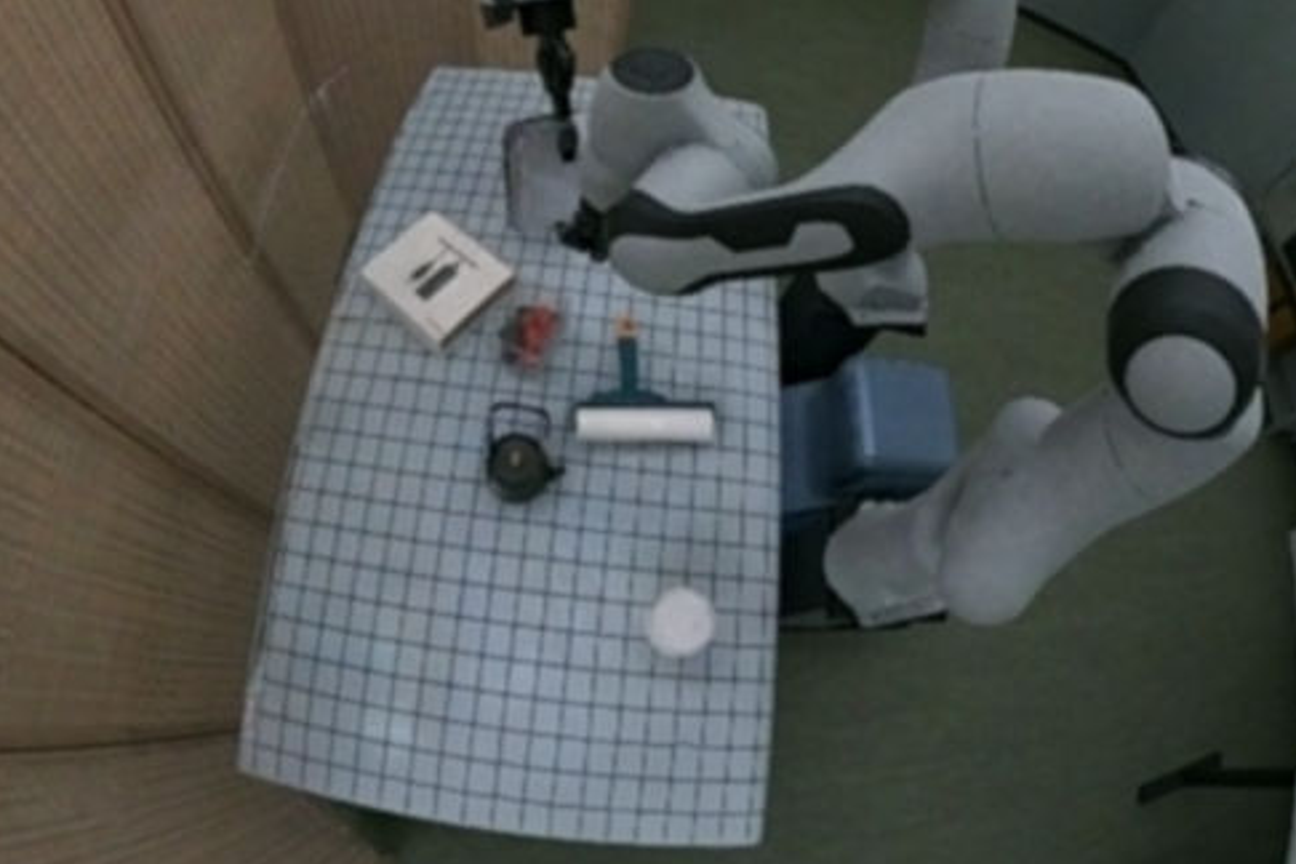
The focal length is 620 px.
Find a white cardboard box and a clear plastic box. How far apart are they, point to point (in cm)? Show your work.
White cardboard box: at (433, 252), depth ≈ 93.0 cm
Clear plastic box: at (537, 310), depth ≈ 86.6 cm
Offset in the image plane ≈ 20.8 cm
Depth offset = 93.0 - 86.6 = 6.4 cm
Distance = √(offset in the image plane² + depth offset²) = √(20.8² + 6.4²) = 21.8 cm
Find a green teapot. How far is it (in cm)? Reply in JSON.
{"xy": [518, 494], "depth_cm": 80.6}
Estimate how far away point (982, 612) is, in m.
0.473
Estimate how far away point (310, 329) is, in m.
1.487
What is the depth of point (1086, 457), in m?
0.375
